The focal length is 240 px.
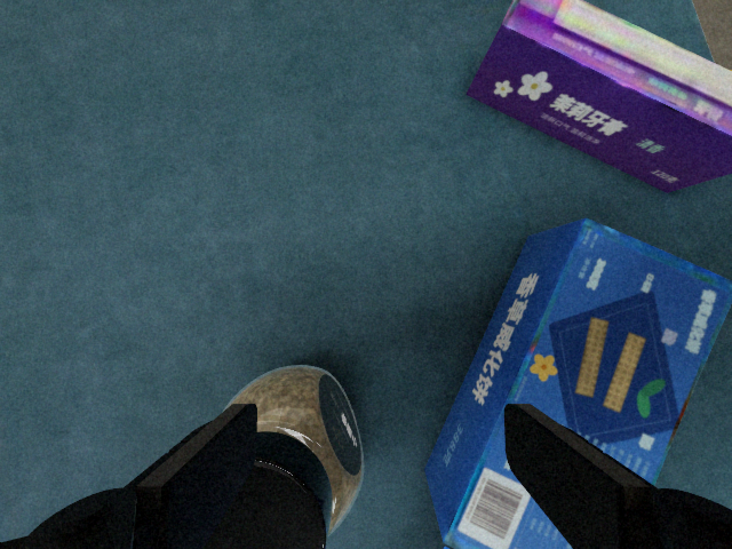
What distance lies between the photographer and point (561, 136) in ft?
0.66

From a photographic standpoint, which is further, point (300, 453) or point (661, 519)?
point (300, 453)

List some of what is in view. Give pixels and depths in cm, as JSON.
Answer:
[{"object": "glass jar", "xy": [334, 440], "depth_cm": 13.4}, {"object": "purple box", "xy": [538, 68], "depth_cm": 16.4}]

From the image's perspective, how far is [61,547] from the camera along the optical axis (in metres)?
0.03

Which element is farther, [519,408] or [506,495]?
[506,495]

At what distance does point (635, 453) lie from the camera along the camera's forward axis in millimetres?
140

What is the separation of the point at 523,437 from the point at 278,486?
9.7 cm

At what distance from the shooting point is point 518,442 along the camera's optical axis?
75 mm

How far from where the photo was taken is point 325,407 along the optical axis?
0.471ft

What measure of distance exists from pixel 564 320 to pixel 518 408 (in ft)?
0.33

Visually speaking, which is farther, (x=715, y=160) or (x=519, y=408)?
(x=715, y=160)

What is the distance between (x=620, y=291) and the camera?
0.475 feet

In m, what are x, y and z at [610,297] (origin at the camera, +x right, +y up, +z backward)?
(0.147, -0.014, -0.145)

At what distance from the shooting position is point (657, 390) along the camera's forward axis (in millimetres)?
142

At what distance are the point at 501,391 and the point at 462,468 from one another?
0.06 meters

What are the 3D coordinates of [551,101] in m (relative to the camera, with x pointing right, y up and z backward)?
(0.138, 0.129, -0.178)

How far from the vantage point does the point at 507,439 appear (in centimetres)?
8.1

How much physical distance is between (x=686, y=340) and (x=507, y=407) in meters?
0.16
